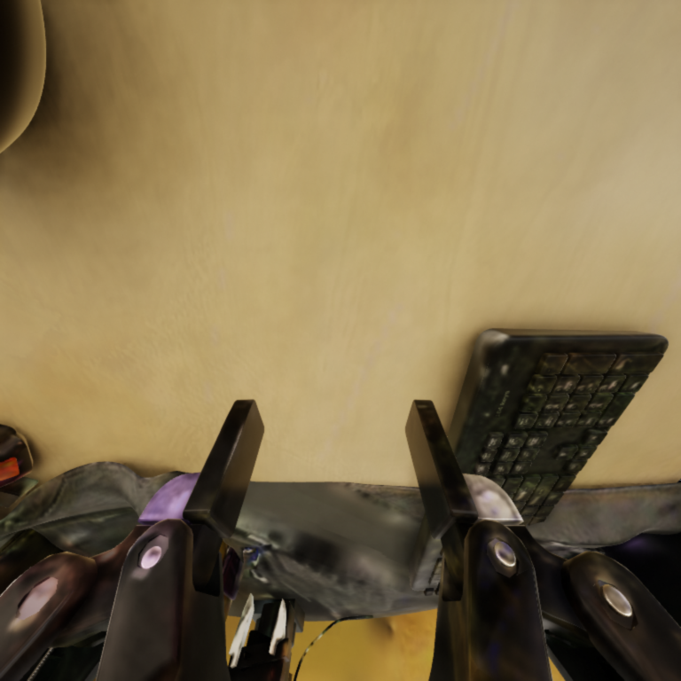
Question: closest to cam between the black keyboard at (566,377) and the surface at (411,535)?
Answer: the black keyboard at (566,377)

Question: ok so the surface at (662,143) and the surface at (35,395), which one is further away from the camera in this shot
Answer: the surface at (35,395)

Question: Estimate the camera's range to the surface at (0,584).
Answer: about 12.3 in

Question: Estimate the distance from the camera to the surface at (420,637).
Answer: about 34.3 in

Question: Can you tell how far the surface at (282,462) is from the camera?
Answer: about 10.5 in

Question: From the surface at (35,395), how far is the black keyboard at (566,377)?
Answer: about 19.7 in

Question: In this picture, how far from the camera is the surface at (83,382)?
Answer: about 8.8 in

